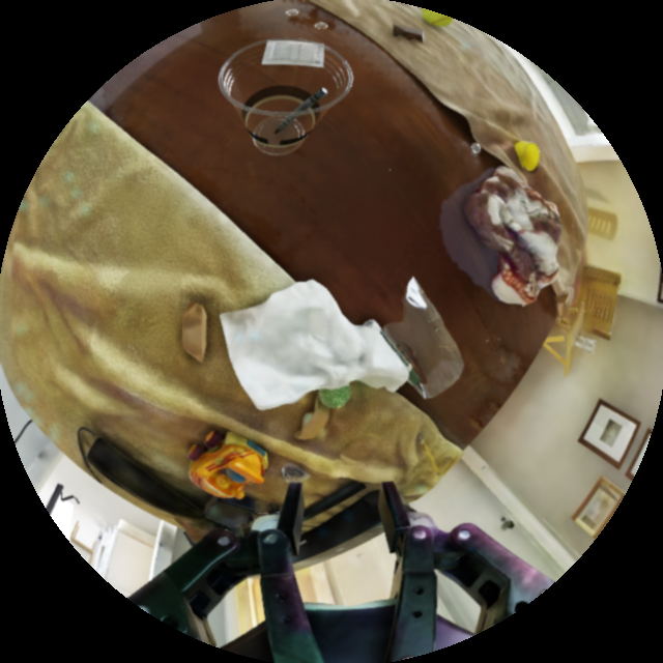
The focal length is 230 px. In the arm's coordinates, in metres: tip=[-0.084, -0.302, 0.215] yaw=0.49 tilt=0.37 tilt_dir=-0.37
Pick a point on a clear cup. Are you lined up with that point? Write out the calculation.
Clear cup: pixel (258, 79)
Spot straight below the gripper: (307, 389)
Offset right in the image ≈ -0.044 m
Offset up in the image ≈ 0.299 m
Image right, in the arm's axes = (cos(yaw), sin(yaw)) = (cos(0.49), sin(0.49)) = (0.882, 0.471)
Image up, in the arm's axes = (-sin(yaw), cos(yaw)) = (-0.471, 0.882)
Move = offset right * image right + offset up * image up = -0.044 * (0.882, 0.471) + 0.299 * (-0.471, 0.882) = (-0.180, 0.243) m
Target = tip + move = (-0.084, -0.302) + (-0.180, 0.243) = (-0.264, -0.059) m
Distance to move = sqrt((-0.180)^2 + 0.243^2) = 0.302 m
Lined up (within 0.02 m)? 0.302 >= 0.02, so no
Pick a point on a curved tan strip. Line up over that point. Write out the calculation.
Curved tan strip: pixel (319, 420)
Spot straight below the gripper: (307, 389)
Offset right in the image ≈ 0.017 m
Offset up in the image ≈ -0.064 m
Image right, in the arm's axes = (cos(yaw), sin(yaw)) = (cos(0.49), sin(0.49)) = (0.882, 0.471)
Image up, in the arm's axes = (-sin(yaw), cos(yaw)) = (-0.471, 0.882)
Move = offset right * image right + offset up * image up = 0.017 * (0.882, 0.471) + (-0.064) * (-0.471, 0.882) = (0.045, -0.048) m
Target = tip + move = (-0.084, -0.302) + (0.045, -0.048) = (-0.039, -0.350) m
Distance to move = sqrt(0.045^2 + (-0.048)^2) = 0.066 m
Lined up already (within 0.02 m)? 0.066 >= 0.02, so no
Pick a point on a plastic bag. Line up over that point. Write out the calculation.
Plastic bag: pixel (428, 367)
Spot straight below the gripper: (307, 389)
Offset right in the image ≈ 0.152 m
Offset up in the image ≈ -0.003 m
Image right, in the arm's axes = (cos(yaw), sin(yaw)) = (cos(0.49), sin(0.49)) = (0.882, 0.471)
Image up, in the arm's axes = (-sin(yaw), cos(yaw)) = (-0.471, 0.882)
Move = offset right * image right + offset up * image up = 0.152 * (0.882, 0.471) + (-0.003) * (-0.471, 0.882) = (0.135, 0.069) m
Target = tip + move = (-0.084, -0.302) + (0.135, 0.069) = (0.051, -0.233) m
Distance to move = sqrt(0.135^2 + 0.069^2) = 0.152 m
Lined up already (within 0.02 m)? 0.152 >= 0.02, so no
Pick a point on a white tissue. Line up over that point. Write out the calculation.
White tissue: pixel (333, 350)
Spot straight below the gripper: (307, 389)
Offset right in the image ≈ 0.029 m
Offset up in the image ≈ 0.035 m
Image right, in the arm's axes = (cos(yaw), sin(yaw)) = (cos(0.49), sin(0.49)) = (0.882, 0.471)
Image up, in the arm's axes = (-sin(yaw), cos(yaw)) = (-0.471, 0.882)
Move = offset right * image right + offset up * image up = 0.029 * (0.882, 0.471) + 0.035 * (-0.471, 0.882) = (0.009, 0.045) m
Target = tip + move = (-0.084, -0.302) + (0.009, 0.045) = (-0.075, -0.257) m
Distance to move = sqrt(0.009^2 + 0.045^2) = 0.046 m
Lined up already (within 0.02 m)? 0.046 >= 0.02, so no
